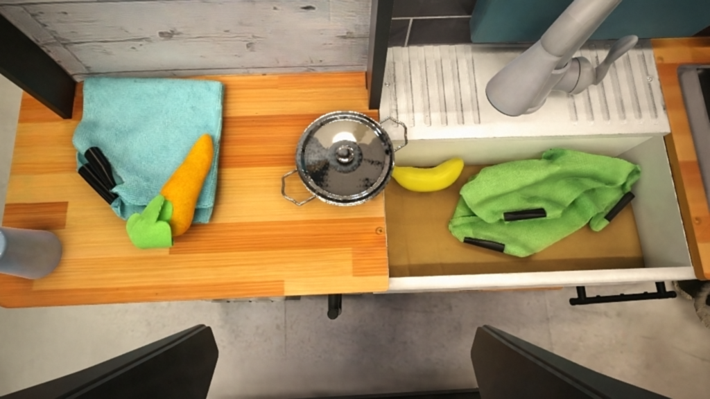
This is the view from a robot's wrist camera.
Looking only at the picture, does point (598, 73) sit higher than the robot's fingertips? Yes
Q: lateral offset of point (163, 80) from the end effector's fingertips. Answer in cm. Left 20.6 centimeters
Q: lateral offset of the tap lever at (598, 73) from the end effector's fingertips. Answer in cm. Right 24.6 centimeters
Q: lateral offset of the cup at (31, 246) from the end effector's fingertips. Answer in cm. Left 29.7 centimeters
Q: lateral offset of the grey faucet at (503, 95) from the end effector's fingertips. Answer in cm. Right 11.4 centimeters
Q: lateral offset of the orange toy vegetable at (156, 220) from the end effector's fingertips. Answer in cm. Left 17.7 centimeters
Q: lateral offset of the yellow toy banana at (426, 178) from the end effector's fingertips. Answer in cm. Right 9.1 centimeters
